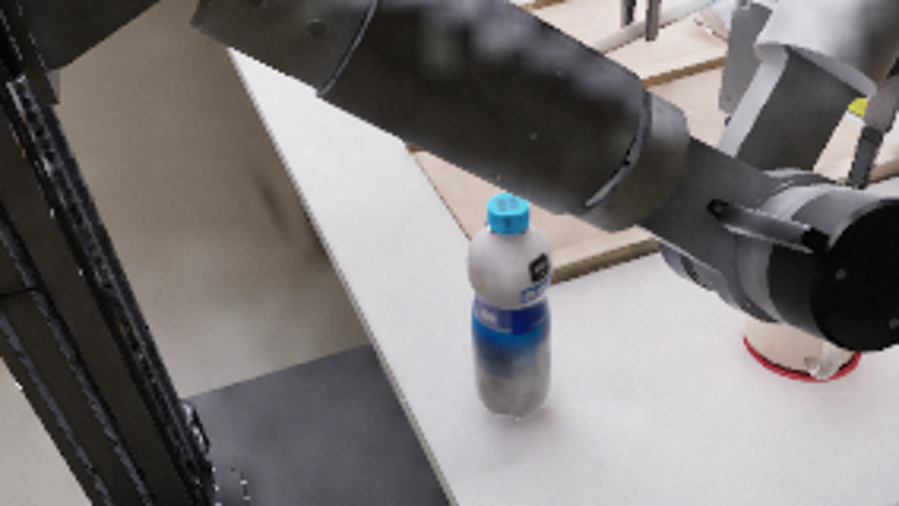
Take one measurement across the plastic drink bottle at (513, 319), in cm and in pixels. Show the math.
True size ~ 5.9 cm
Edges: (471, 319), (550, 319)
Apparent size = 550 - 471 = 79 px
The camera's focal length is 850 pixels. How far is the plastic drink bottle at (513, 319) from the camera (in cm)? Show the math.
Distance from the camera = focal length * true size / apparent size = 850 * 5.9 / 79 = 63.5 cm
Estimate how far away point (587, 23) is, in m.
1.198
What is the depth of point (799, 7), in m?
0.395
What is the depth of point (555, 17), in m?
1.226
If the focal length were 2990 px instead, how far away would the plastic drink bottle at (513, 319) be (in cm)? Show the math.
Distance from the camera = focal length * true size / apparent size = 2990 * 5.9 / 79 = 223.3 cm
